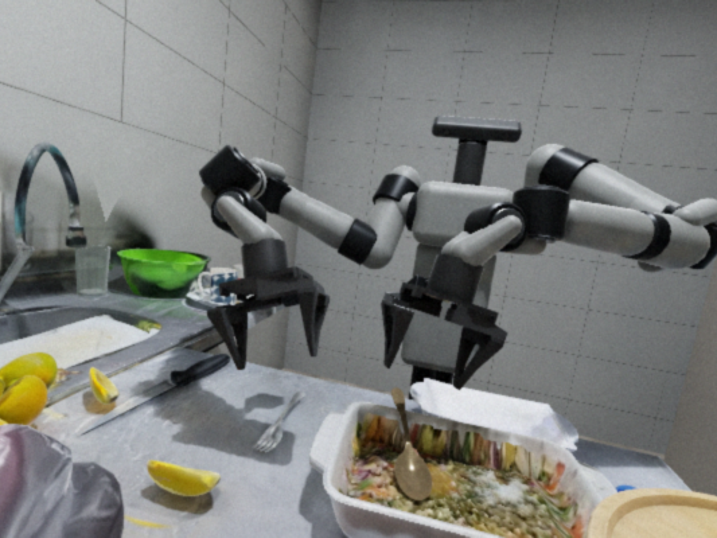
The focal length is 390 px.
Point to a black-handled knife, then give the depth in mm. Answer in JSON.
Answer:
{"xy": [191, 377], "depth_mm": 618}

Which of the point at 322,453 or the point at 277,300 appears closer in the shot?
the point at 322,453

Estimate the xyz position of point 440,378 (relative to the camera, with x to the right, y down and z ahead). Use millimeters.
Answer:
(209, 281, 1001)

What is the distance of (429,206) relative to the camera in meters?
0.804

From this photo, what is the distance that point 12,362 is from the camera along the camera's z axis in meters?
0.464

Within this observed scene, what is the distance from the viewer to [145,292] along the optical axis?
1.110m

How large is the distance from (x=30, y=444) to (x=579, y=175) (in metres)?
0.798

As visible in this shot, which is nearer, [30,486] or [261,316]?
[30,486]

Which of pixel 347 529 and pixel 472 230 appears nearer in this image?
pixel 347 529

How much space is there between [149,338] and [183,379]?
0.298m

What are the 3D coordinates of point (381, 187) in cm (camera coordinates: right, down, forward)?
(5.0, -18.3, 87.2)

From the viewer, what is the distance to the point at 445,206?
0.798 meters

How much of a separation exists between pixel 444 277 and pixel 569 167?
43.2 centimetres

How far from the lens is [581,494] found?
0.413 meters

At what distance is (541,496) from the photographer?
0.427 meters

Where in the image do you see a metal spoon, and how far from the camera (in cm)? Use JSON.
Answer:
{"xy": [414, 467], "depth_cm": 43.3}

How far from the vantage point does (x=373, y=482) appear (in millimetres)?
409

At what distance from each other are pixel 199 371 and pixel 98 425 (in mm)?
176

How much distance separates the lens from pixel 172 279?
1.109 m
